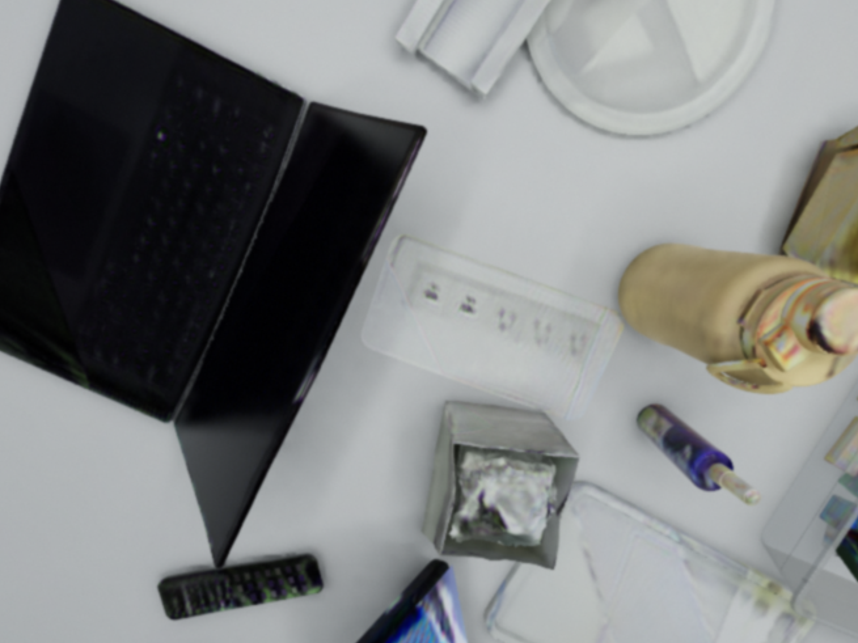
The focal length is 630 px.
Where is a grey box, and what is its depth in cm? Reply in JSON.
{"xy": [476, 472], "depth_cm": 53.7}
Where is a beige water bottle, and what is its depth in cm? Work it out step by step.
Location: (746, 311)
Edges: (716, 378), (774, 255)
Apparent span = √((774 - 716)² + (378 - 255)²) = 136 px
Actual span ≈ 9.2 cm
Distance from the camera = focal length × actual span / apparent span = 630 × 9.2 / 136 = 42.6 cm
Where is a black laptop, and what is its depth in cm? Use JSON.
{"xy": [134, 155], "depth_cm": 58.3}
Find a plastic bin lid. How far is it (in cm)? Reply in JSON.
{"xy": [675, 627], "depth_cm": 71.8}
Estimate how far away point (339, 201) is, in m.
0.469
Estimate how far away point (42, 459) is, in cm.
67.0
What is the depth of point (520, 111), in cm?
58.9
